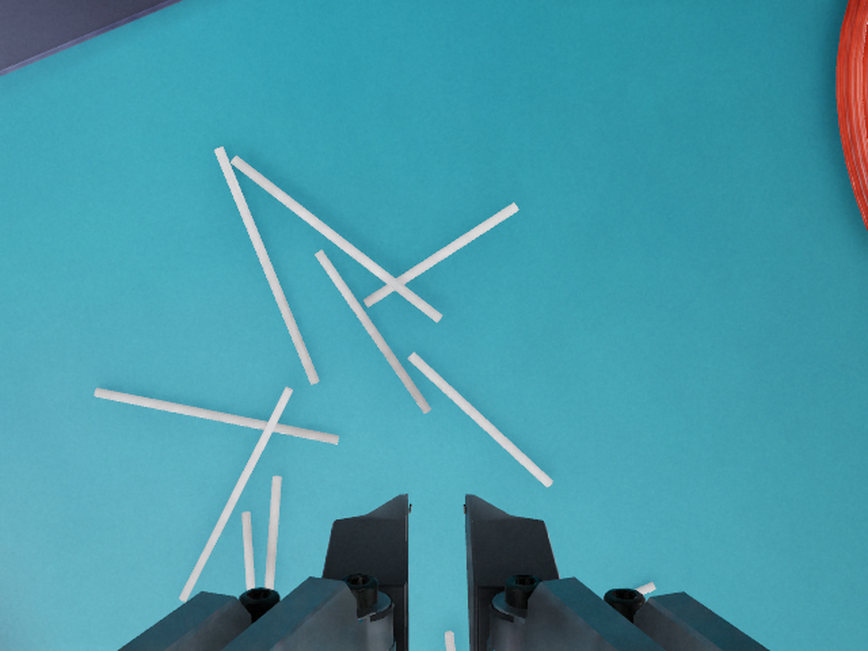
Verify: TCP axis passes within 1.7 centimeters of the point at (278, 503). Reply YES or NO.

NO

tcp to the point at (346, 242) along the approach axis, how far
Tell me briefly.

About 3.0 centimeters along the axis.

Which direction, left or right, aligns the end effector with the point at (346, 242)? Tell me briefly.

The answer is left.

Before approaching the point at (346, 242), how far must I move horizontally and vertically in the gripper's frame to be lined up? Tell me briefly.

Move 2.1 centimeters left and 5.3 centimeters up.

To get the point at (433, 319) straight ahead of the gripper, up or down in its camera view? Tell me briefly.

Up, toward the point at (433, 319).

